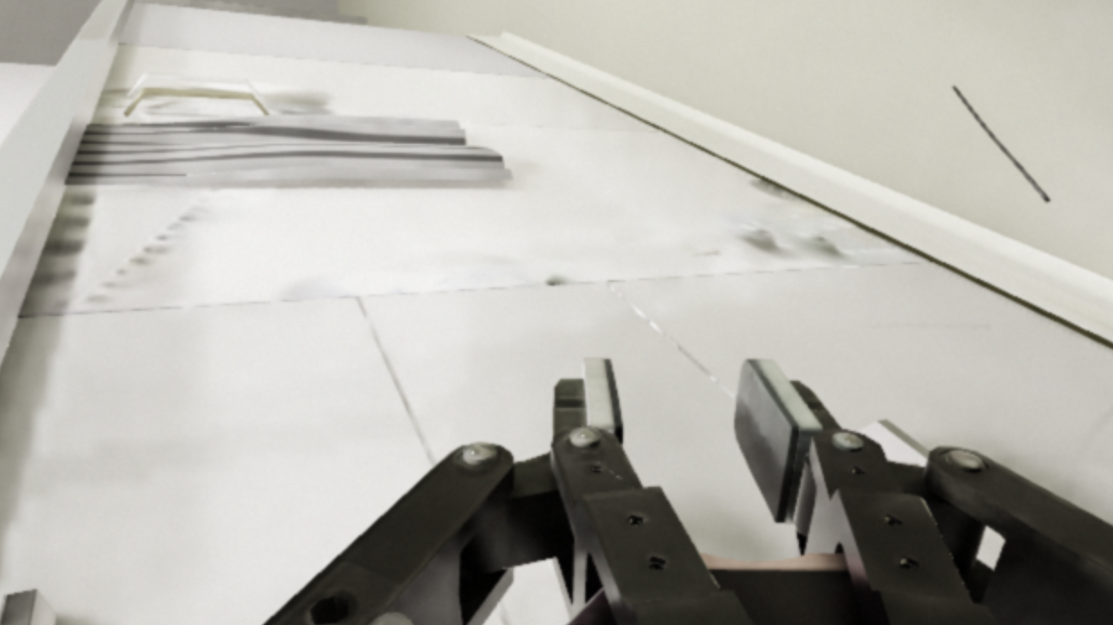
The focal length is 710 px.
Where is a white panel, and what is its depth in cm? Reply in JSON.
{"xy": [403, 239], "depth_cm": 58.0}
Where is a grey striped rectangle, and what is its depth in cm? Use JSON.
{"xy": [345, 144], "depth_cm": 74.4}
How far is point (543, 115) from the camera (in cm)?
111.3
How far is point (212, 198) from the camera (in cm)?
60.0
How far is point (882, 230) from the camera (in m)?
0.79
